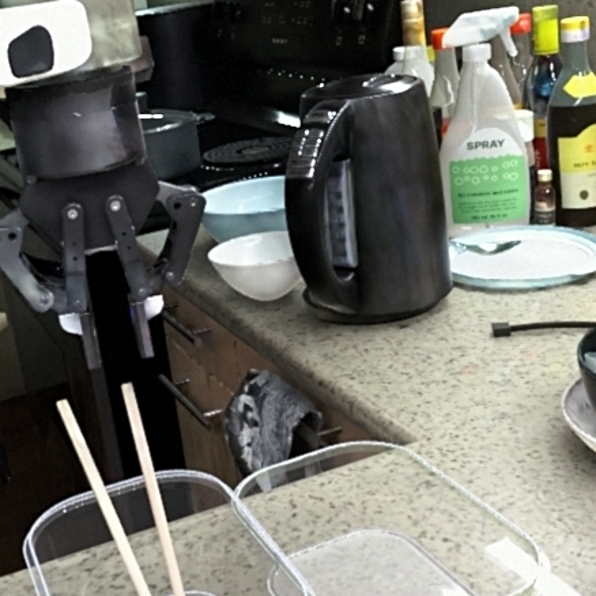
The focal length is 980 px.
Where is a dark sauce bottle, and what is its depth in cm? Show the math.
Pixel: (574, 154)
Endpoints: (571, 42), (581, 228)
Span in the image = sqrt((581 - 571)^2 + (228 - 42)^2) = 186 px
True span: about 22.4 cm
Depth = focal length * true span / span in the image = 980 * 22.4 / 186 = 118.0 cm
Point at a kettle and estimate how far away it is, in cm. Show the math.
Pixel: (369, 211)
Endpoints: (350, 77), (376, 315)
Span in the image = sqrt((376 - 350)^2 + (315 - 77)^2) = 239 px
True span: about 24.0 cm
Depth = focal length * true span / span in the image = 980 * 24.0 / 239 = 98.4 cm
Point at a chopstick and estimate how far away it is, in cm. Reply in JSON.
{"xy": [131, 406], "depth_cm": 64.7}
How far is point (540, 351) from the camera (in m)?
0.896
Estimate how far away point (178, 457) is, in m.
1.625
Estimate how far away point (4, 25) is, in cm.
49.8
